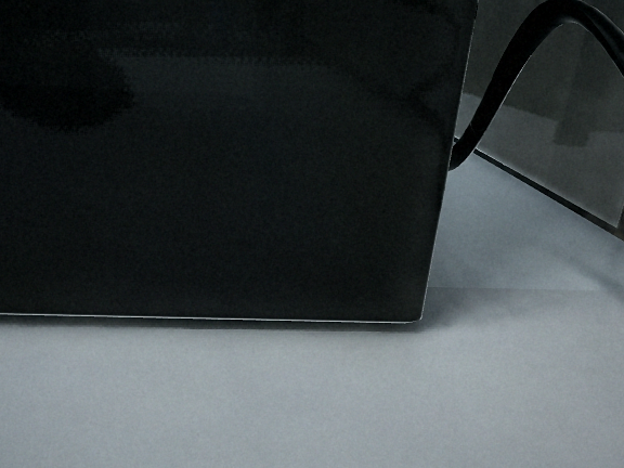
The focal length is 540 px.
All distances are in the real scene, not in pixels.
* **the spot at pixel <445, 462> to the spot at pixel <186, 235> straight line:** 8 centimetres.
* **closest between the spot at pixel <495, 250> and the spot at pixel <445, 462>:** The spot at pixel <445, 462>.
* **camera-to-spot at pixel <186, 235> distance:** 14 centimetres.
